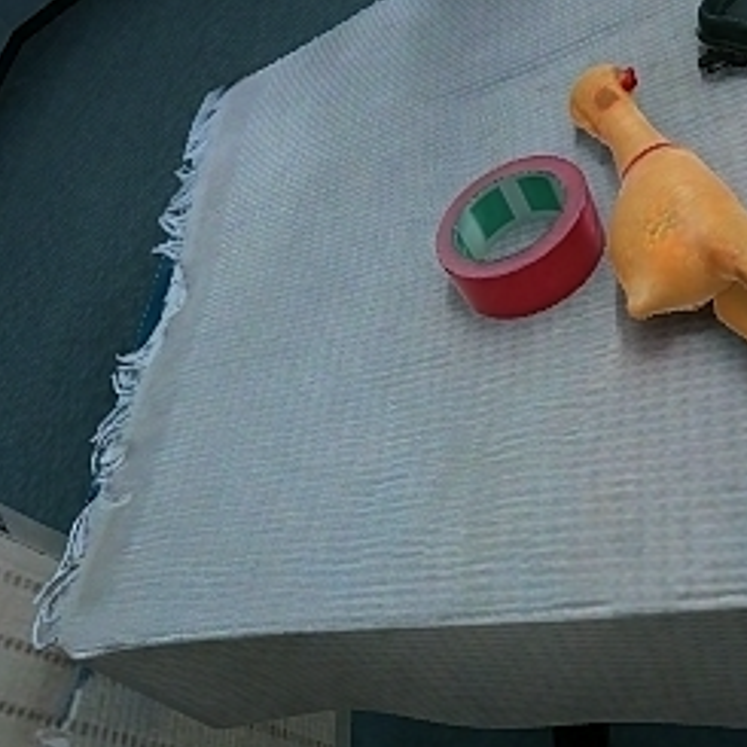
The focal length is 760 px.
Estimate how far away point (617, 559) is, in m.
0.389
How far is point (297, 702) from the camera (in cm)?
62.9
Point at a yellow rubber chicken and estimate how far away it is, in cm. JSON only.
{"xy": [666, 260], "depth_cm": 39.1}
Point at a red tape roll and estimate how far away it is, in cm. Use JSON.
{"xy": [458, 236], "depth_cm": 52.1}
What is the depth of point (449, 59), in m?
0.705
